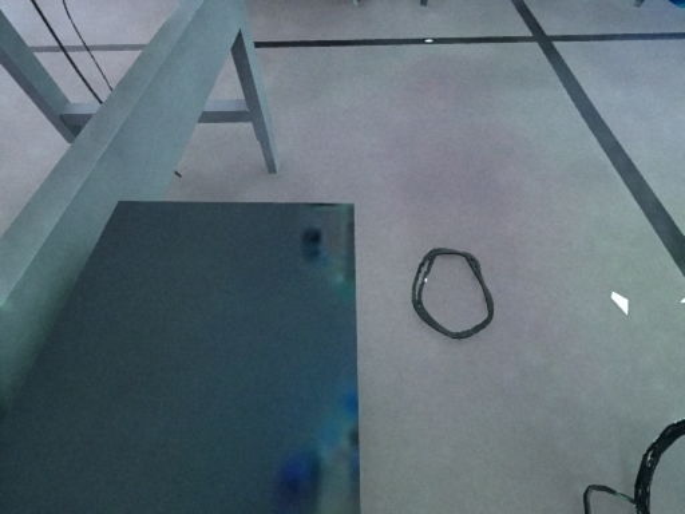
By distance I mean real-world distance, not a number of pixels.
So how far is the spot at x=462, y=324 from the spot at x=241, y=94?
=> 131.7 cm
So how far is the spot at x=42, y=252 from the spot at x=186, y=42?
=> 42.1 cm
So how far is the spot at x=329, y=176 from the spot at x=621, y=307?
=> 90.7 cm
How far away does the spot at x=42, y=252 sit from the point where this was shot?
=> 29.5 cm
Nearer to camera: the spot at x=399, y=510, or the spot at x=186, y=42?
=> the spot at x=186, y=42
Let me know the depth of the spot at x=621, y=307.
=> 84.4 cm
